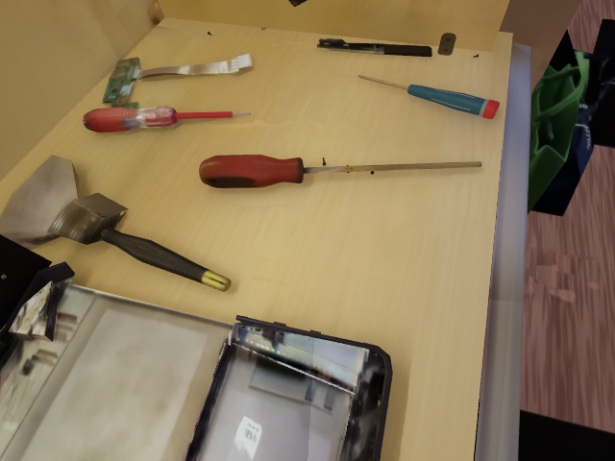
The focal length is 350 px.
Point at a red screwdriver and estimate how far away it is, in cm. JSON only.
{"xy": [112, 119], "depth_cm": 33.4}
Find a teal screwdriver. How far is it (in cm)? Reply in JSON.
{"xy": [491, 109], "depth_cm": 30.1}
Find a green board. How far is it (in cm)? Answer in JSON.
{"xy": [118, 89], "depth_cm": 38.5}
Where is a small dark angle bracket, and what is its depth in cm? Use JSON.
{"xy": [449, 44], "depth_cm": 37.5}
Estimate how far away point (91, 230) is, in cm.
26.4
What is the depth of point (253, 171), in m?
0.274
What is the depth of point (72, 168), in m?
0.306
